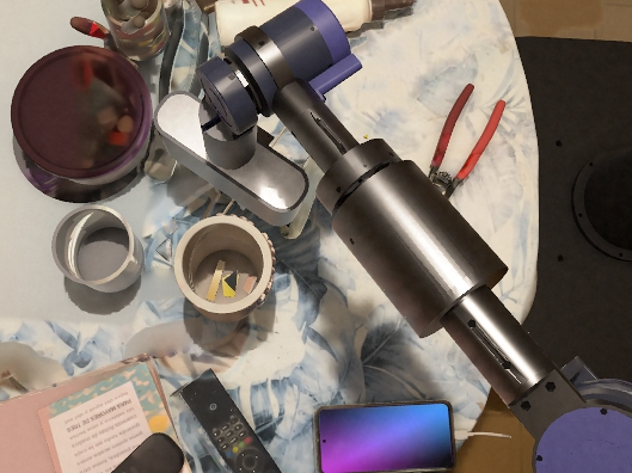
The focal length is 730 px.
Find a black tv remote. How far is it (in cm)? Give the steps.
Location: (210, 417)
Edges: (211, 443), (246, 419)
Size in pixels = √((246 - 211)² + (443 - 419)²) = 42 px
Physical size ≈ 4.4 cm
Depth = focal length × physical size / size in pixels = 730 × 4.4 / 42 = 76.5 cm
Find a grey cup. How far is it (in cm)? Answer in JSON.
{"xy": [77, 247], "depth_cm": 82.2}
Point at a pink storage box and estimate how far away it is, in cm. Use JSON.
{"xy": [10, 434], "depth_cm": 68.3}
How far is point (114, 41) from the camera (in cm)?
82.9
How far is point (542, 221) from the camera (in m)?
1.202
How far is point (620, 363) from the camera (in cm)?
116.7
